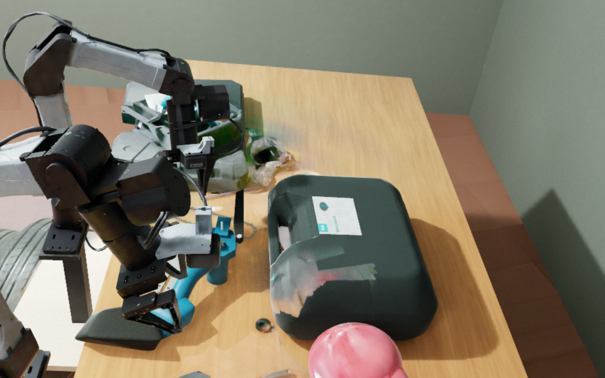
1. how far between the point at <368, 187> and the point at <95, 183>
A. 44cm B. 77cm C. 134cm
B
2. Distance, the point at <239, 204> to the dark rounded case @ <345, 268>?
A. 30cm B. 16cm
A
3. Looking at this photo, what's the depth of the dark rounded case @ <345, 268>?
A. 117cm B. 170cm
A
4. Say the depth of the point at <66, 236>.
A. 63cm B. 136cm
B
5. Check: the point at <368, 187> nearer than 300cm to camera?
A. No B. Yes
B
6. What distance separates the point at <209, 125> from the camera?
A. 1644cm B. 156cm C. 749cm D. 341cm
B
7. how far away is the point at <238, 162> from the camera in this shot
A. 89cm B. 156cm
B
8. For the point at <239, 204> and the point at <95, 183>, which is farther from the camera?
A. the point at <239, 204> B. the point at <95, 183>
A
